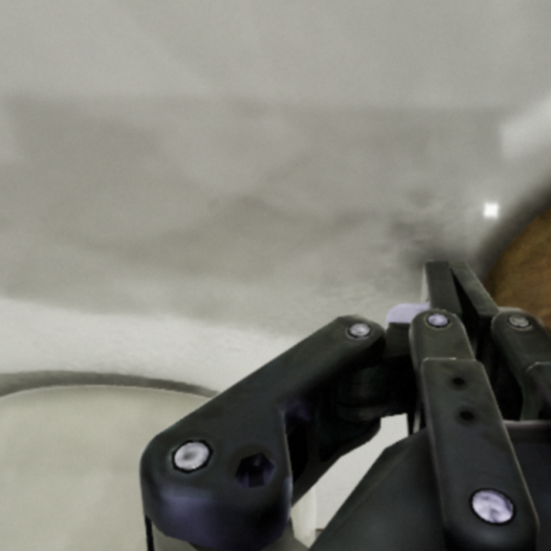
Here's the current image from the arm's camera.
Q: Tell me the distance from the camera to the spot at pixel (x=50, y=226).
A: About 16.2 centimeters.
Q: Work out how far the spot at pixel (x=243, y=409) is from the spot at pixel (x=54, y=50).
A: About 8.2 centimeters.
Q: Give me the depth of the spot at pixel (x=243, y=409).
A: About 9.6 centimeters.
Q: Along the viewing direction, how far away is the spot at pixel (x=31, y=7)?
A: About 10.2 centimeters.
Q: If I'm looking through this camera, how far away is the spot at pixel (x=54, y=50)?
A: About 11.0 centimeters.
Q: Work out how far the spot at pixel (x=519, y=107) is from the camera's viewpoint.
A: About 10.7 centimeters.
